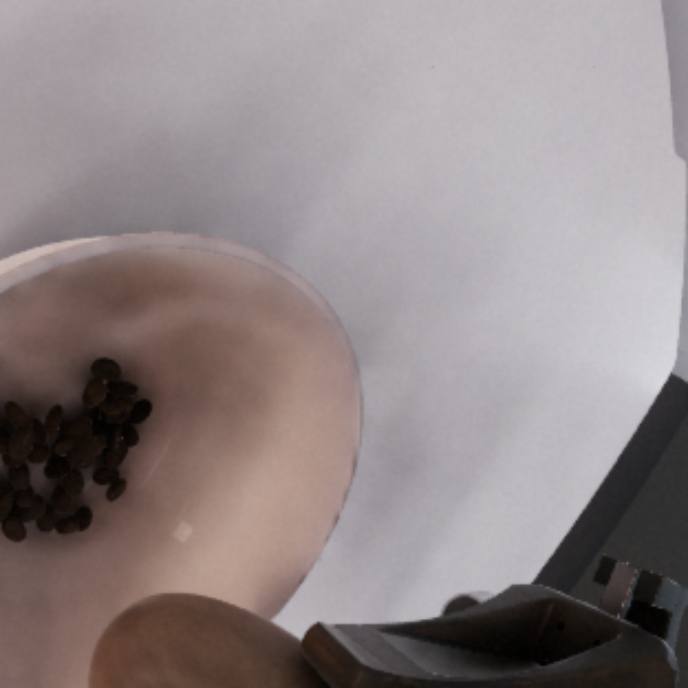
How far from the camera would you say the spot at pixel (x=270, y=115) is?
18.2 cm

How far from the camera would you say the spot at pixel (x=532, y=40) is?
25.3 cm

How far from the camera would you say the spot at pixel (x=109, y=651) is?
8.4 cm

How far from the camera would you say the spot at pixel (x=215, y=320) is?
16.6 cm

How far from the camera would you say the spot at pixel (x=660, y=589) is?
11.0 cm

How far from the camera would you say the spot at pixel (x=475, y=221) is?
28.6 cm

